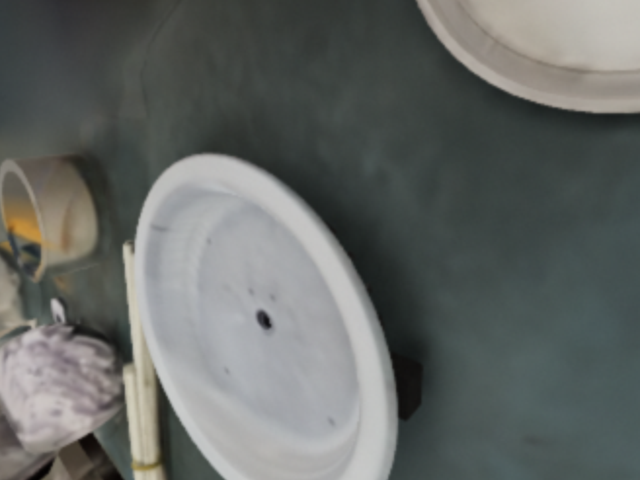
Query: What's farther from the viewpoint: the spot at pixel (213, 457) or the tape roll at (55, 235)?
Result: The tape roll at (55, 235) is farther.
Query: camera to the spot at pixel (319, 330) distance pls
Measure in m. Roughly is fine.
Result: The spot at pixel (319, 330) sits about 0.19 meters away.
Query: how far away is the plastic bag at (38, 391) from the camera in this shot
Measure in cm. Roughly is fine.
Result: That's 33 centimeters.
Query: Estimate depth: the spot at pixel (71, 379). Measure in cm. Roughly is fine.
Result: 34 centimeters from the camera.
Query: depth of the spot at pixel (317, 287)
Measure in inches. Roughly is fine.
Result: Estimated at 7 inches.
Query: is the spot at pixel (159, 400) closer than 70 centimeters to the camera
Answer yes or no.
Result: Yes.
